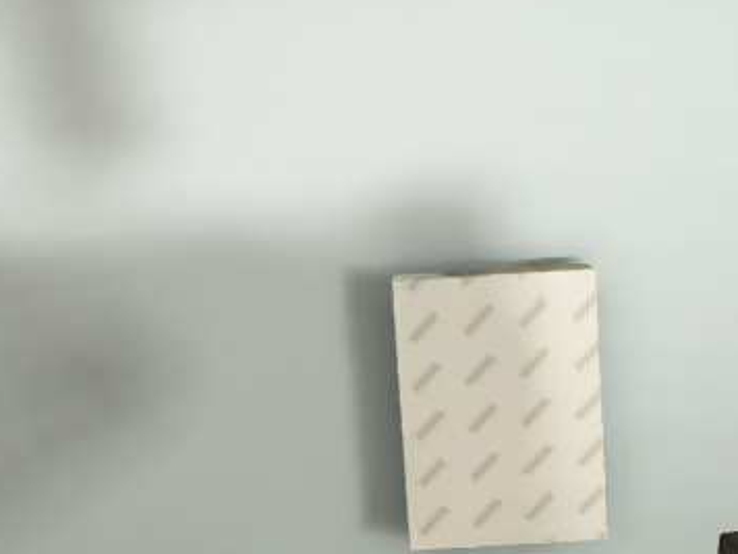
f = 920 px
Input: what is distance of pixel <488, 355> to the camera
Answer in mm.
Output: 163 millimetres
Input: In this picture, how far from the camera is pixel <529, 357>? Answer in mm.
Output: 163 millimetres
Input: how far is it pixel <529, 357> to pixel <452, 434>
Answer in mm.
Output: 20 millimetres
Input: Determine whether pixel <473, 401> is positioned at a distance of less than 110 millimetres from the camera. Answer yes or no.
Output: no
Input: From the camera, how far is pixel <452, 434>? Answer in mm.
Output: 166 millimetres
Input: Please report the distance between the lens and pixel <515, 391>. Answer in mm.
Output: 164 millimetres
